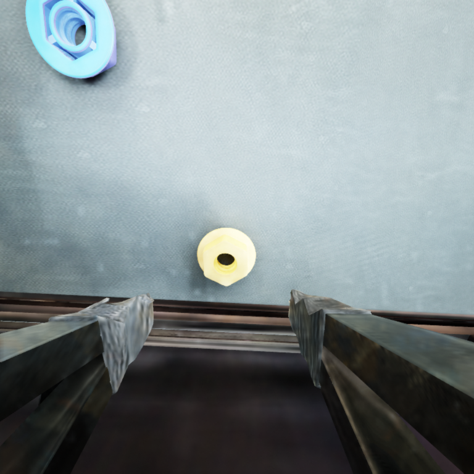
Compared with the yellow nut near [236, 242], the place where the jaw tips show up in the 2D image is lower.
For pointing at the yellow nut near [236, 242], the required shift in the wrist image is up.
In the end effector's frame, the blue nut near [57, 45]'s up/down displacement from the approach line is 98 mm up.
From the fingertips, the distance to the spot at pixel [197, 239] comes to 50 mm.
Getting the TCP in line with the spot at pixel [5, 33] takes 99 mm left and 107 mm up.
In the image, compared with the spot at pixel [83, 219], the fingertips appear lower.
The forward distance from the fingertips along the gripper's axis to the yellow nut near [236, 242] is 38 mm.
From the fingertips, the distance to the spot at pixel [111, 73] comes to 116 mm.
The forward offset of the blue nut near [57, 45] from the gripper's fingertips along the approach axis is 37 mm.
